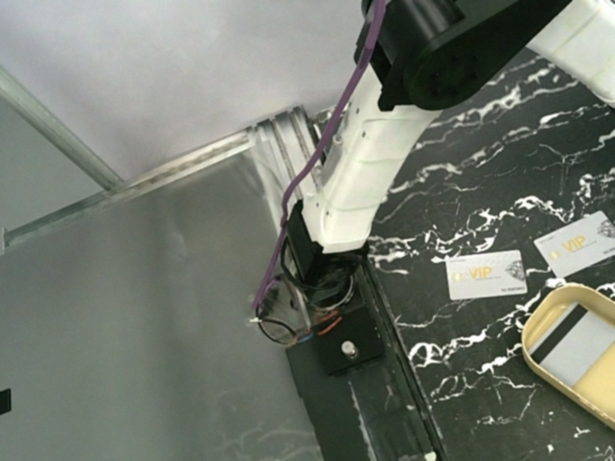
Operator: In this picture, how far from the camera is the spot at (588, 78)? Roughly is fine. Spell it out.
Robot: Eighteen inches.
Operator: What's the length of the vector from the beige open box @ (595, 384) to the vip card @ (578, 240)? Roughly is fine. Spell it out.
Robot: Six inches.
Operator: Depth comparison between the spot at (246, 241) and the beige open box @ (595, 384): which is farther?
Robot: The spot at (246, 241).
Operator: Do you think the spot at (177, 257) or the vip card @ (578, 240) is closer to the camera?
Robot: The vip card @ (578, 240).
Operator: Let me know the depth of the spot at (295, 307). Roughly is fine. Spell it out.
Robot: Twenty-nine inches.
